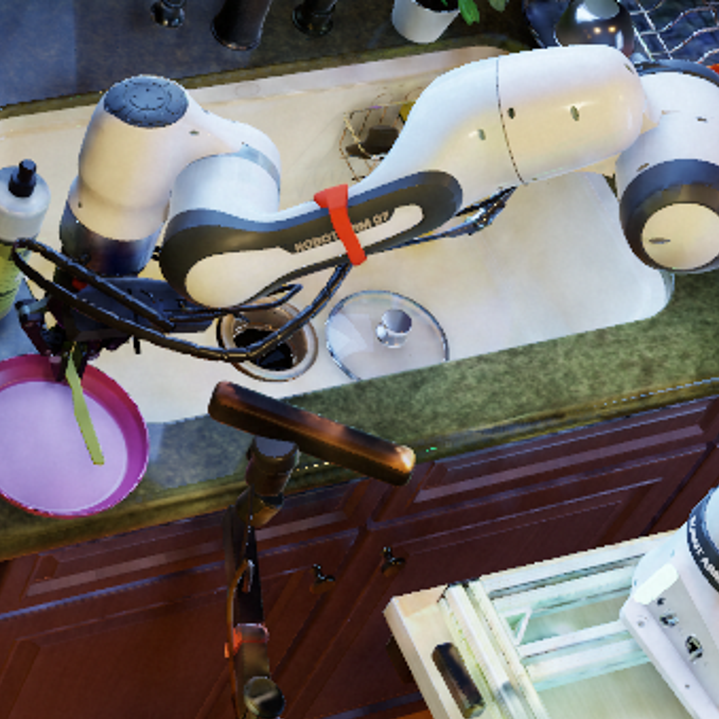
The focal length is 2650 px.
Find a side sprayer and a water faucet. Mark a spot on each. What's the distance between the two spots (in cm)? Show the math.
Side sprayer: pixel (306, 22), depth: about 293.2 cm
Water faucet: pixel (236, 32), depth: about 287.7 cm
Difference in the image plane: about 8.1 cm
Depth difference = 293.2 - 287.7 = 5.5 cm
Distance = sqrt(difference in the image plane^2 + depth difference^2) = sqrt(8.1^2 + 5.5^2) = 9.8 cm
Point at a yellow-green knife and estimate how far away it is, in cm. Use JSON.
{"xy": [88, 423], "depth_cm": 247.1}
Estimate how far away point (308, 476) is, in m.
2.605
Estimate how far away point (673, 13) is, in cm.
310.7
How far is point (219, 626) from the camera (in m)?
2.905
